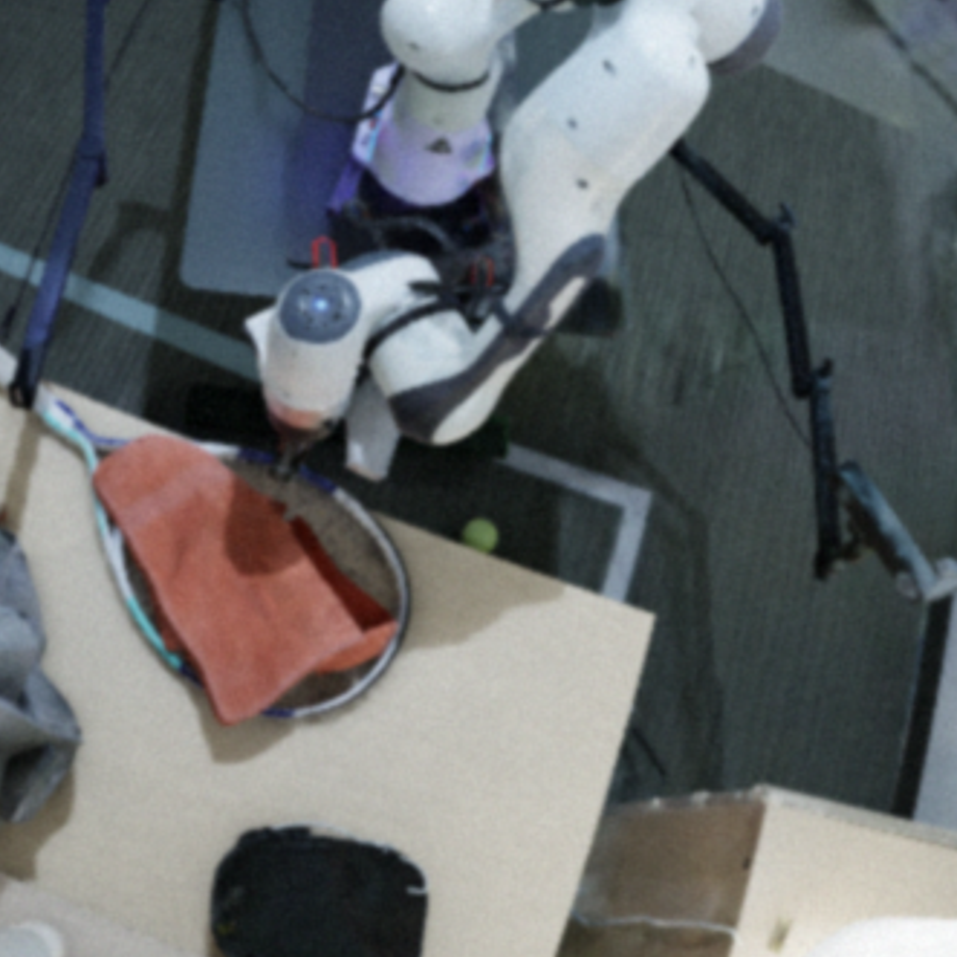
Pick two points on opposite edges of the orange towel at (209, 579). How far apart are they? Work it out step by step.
True size ≈ 19.7 cm
Edges: (156, 618), (300, 514)
Apparent size = √((300 − 156)² + (618 − 514)²) = 178 px
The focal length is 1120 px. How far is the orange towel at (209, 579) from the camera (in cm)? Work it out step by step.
Depth = focal length × true size / apparent size = 1120 × 19.7 / 178 = 124.0 cm
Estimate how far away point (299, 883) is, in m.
1.052
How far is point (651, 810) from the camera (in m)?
1.557
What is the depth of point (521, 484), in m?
2.137
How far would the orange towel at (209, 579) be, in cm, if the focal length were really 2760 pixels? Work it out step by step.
Depth = focal length × true size / apparent size = 2760 × 19.7 / 178 = 305.5 cm
